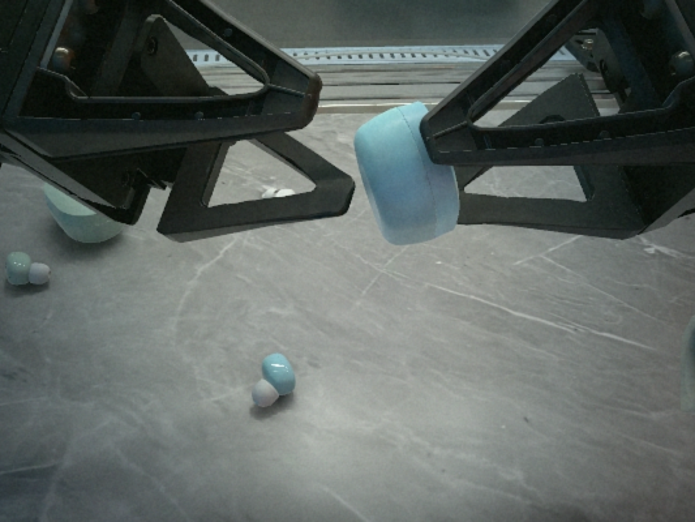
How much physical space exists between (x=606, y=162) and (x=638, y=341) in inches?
7.96

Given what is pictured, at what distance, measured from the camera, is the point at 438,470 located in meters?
0.28

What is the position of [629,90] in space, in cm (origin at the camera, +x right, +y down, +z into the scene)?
(11.1, -6.7, 26.1)

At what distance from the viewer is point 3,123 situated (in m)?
0.17

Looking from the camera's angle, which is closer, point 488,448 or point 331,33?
point 488,448

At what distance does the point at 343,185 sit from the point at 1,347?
207 millimetres

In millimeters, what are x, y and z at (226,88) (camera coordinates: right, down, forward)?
(-112, -160, 597)

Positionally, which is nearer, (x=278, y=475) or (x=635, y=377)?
(x=278, y=475)

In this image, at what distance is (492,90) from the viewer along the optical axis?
18.7cm

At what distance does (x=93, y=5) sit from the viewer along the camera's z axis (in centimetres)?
17.7

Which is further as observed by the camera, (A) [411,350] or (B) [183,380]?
(A) [411,350]

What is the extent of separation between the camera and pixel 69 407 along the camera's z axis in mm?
302

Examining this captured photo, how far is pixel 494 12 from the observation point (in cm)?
77.2

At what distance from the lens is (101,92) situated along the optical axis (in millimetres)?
181

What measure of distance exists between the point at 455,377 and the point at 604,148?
6.95 inches

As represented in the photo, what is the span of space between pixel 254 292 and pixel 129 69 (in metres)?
0.17

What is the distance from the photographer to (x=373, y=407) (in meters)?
0.31

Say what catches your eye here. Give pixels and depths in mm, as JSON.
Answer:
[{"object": "blue earbud", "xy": [278, 383], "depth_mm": 304}, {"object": "light blue charging case", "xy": [407, 183], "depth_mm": 195}, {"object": "green earbud", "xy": [14, 274], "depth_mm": 355}]
